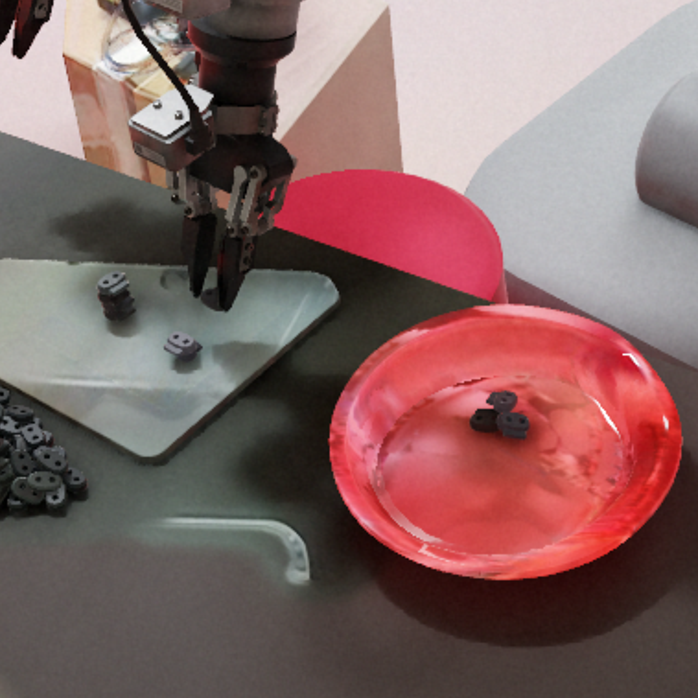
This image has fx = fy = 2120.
Query: Say the depth of the red bowl seen at (595, 378). (in meters)
Result: 1.38 m
Query: From the camera, how far is pixel (365, 422)? (in meters)
Result: 1.37 m
Query: What distance is pixel (625, 485) from the camera at? (in meters)
Result: 1.32 m
Query: From where this photo was taken, how far away is pixel (586, 361)? (in meters)
Result: 1.39 m
Query: Does pixel (391, 91) appear deeper in the image than pixel (284, 317)? Write 1 for yes and 0 for no.
Result: 1
Query: How far away from the viewer does pixel (210, 4) sit? (in meters)
Result: 1.28 m
Query: Is pixel (619, 450) less than 0.81 m away from where the picture was taken? Write 1 for yes and 0 for no.
Result: 0
